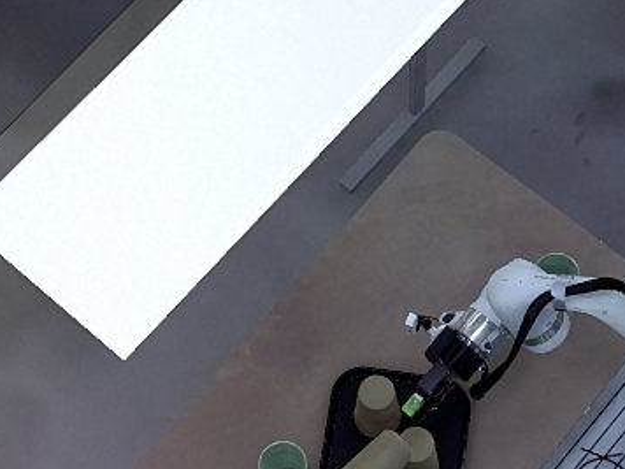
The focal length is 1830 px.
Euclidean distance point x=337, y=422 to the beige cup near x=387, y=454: 1.2 feet
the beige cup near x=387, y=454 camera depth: 10.2 feet
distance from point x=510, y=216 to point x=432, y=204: 0.5 feet
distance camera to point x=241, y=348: 11.6 feet
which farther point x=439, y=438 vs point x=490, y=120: point x=490, y=120
